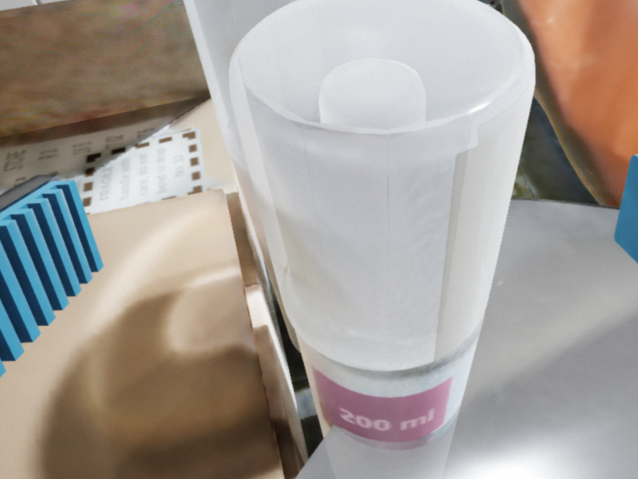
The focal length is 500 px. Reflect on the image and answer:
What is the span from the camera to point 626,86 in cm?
27.7

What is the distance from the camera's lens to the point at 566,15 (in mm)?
327

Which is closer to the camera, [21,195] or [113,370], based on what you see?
[21,195]

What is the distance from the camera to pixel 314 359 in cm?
12.4

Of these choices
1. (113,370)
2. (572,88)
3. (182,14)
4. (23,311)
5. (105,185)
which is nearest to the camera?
(23,311)

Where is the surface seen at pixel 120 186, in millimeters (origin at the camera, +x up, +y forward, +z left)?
(23, 237, 88)

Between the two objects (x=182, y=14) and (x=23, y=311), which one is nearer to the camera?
(x=23, y=311)

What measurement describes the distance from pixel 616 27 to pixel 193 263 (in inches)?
11.58

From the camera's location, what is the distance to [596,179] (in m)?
0.279

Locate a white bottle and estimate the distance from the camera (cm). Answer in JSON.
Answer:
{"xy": [423, 388], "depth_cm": 11.8}

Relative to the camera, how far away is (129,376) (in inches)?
5.41

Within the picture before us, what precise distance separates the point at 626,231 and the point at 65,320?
136 mm

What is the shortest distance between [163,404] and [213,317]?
0.085 ft

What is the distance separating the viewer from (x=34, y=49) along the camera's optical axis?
0.687 feet

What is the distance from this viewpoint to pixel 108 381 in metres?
0.137

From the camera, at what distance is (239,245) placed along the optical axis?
0.202 metres

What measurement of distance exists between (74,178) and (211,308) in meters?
0.138

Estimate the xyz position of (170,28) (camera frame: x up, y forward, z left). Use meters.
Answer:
(0.085, 0.215, 0.059)
